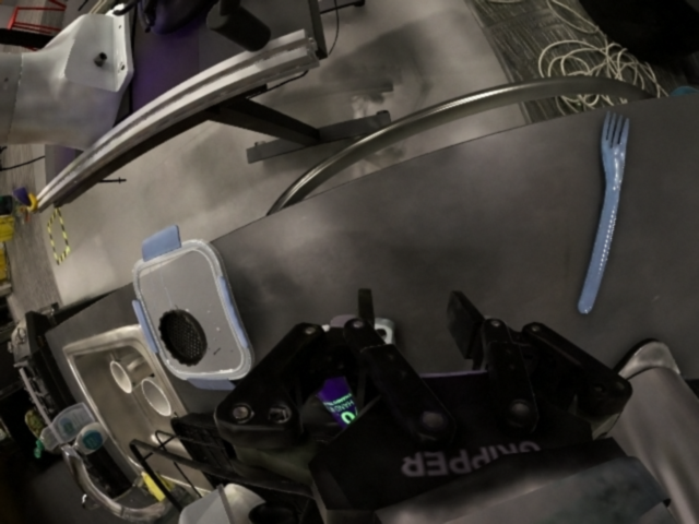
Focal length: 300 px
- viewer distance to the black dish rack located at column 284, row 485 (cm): 19.6
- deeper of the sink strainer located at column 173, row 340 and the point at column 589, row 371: sink strainer located at column 173, row 340
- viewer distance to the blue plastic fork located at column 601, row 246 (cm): 19.5
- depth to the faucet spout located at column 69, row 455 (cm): 30.9
